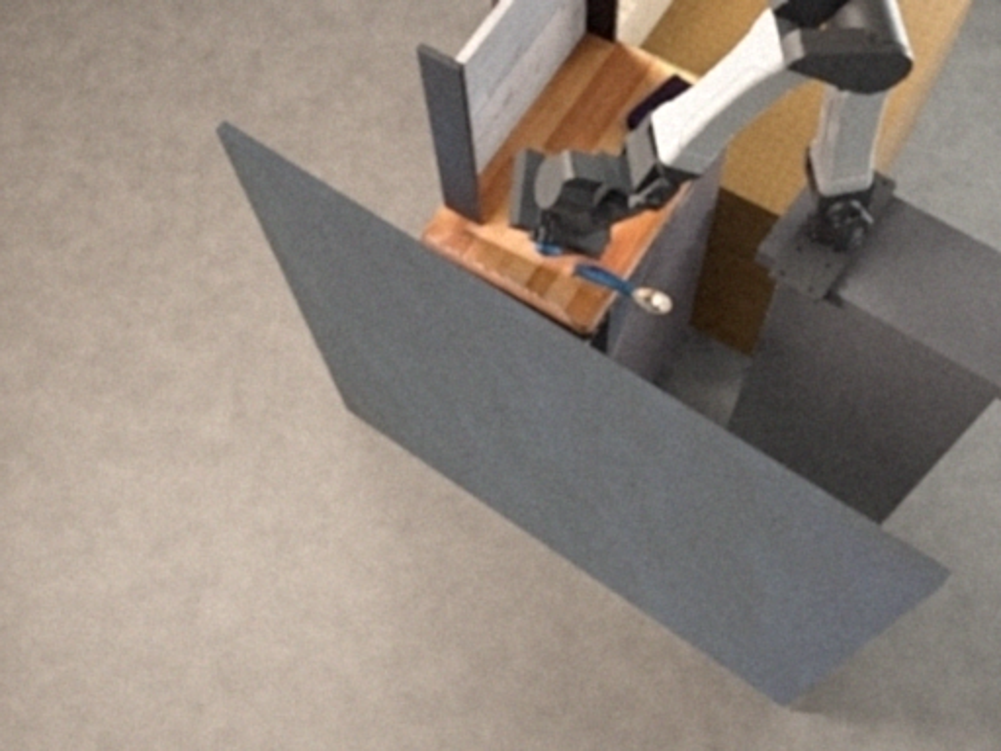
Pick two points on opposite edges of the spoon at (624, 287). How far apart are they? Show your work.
True size ≈ 13.2 cm
Endpoints: (575, 264), (669, 308)
Size in pixels = sqrt((669 - 575)^2 + (308 - 264)^2) = 104 px
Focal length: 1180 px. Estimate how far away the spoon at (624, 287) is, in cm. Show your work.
Distance from the camera = focal length * true size / size in pixels = 1180 * 13.2 / 104 = 149.8 cm
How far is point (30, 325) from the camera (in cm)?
236.5
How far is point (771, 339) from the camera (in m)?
1.66
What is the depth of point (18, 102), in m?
2.58
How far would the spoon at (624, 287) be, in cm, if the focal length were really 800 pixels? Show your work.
Distance from the camera = focal length * true size / size in pixels = 800 * 13.2 / 104 = 101.5 cm
